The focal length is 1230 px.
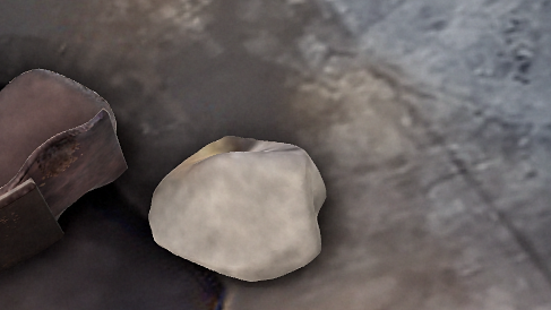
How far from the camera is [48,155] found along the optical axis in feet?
0.973

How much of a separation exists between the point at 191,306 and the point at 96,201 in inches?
1.54

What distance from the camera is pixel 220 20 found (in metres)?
0.351

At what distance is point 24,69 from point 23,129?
0.114ft

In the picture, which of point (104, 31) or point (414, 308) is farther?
point (104, 31)

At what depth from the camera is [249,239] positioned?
0.316 m

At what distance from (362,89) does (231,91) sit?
0.036 metres

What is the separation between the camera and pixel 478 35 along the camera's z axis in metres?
0.347

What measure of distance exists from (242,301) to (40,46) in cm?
9.4

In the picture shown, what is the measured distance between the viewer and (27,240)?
0.315m

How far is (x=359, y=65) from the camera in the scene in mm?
345

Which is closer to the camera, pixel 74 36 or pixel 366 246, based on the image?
pixel 366 246

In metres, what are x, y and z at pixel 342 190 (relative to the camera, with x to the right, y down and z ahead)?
(0.018, 0.010, 0.332)

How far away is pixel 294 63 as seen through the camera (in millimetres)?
345

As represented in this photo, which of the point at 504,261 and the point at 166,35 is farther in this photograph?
the point at 166,35

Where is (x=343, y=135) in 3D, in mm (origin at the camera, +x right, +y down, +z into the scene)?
(19, -5, 337)

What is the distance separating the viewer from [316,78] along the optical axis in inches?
13.53

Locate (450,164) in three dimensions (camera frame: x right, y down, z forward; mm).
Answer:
(48, 3, 334)

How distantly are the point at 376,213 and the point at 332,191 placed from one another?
0.043 ft

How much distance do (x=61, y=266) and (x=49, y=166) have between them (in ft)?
0.124

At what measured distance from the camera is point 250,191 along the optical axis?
0.314 meters
